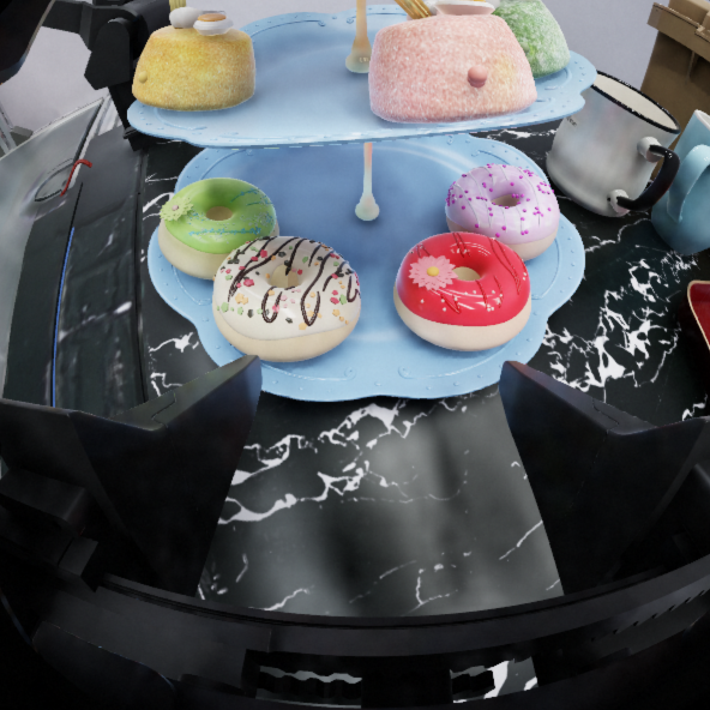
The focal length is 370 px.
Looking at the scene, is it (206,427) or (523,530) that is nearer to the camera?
(206,427)

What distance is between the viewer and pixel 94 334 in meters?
0.189

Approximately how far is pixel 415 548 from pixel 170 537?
107 millimetres

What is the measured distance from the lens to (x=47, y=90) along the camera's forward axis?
1.120 ft

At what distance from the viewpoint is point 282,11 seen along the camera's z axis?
409mm

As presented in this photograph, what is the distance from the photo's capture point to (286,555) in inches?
5.33

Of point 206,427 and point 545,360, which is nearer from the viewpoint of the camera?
point 206,427

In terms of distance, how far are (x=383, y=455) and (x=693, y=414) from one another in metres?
0.201

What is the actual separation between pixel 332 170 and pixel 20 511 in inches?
10.23

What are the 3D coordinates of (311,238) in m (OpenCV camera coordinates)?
(-0.026, -0.069, 0.209)

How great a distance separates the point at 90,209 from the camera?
24.9 cm

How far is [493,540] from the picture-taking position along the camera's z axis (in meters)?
0.137

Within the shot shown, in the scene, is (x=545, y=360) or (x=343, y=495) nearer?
(x=343, y=495)

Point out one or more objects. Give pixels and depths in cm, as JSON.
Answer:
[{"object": "white donut", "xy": [311, 314], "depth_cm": 13.9}, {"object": "yellow cupcake", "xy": [178, 59], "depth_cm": 9.1}, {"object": "pink round pastry", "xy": [440, 67], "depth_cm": 7.4}, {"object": "red round pastry", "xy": [449, 301], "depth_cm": 14.5}, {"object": "white mug", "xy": [618, 162], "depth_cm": 18.4}]

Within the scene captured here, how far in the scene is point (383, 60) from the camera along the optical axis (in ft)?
0.266

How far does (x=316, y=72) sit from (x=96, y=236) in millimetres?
214

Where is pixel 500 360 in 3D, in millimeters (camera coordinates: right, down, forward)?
(65, 2, 153)

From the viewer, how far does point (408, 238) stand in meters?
0.209
